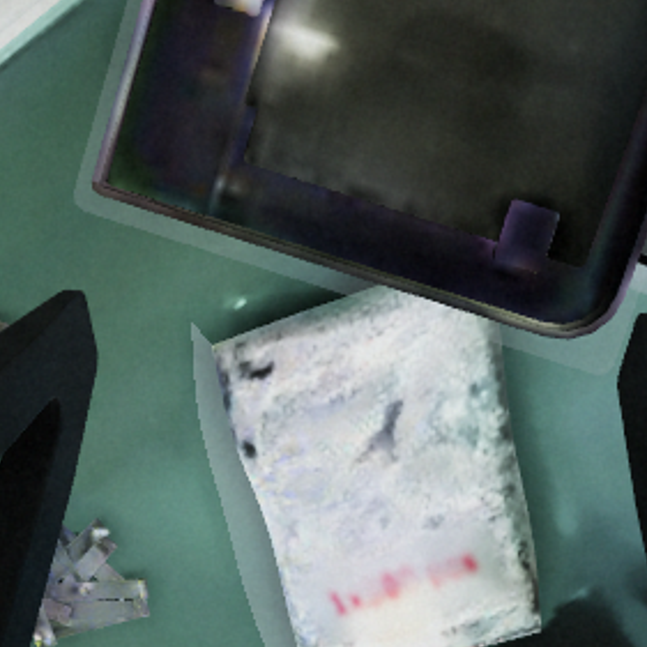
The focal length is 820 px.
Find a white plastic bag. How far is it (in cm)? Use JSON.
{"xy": [390, 560], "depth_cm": 28.3}
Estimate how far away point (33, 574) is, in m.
0.099
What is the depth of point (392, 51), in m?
0.136
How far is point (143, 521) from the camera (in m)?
0.303
